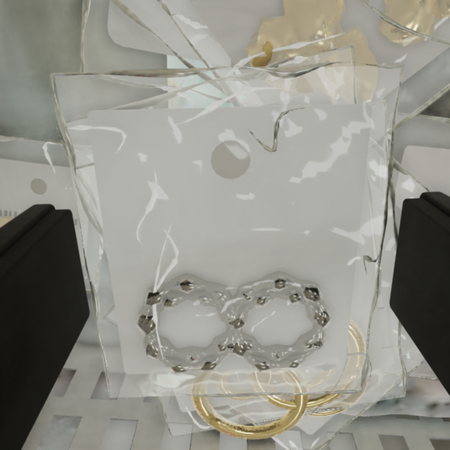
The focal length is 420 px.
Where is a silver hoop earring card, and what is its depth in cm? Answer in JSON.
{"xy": [171, 166], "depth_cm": 7.3}
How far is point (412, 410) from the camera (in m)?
0.110
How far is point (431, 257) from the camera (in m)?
0.064
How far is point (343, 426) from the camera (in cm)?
10.2
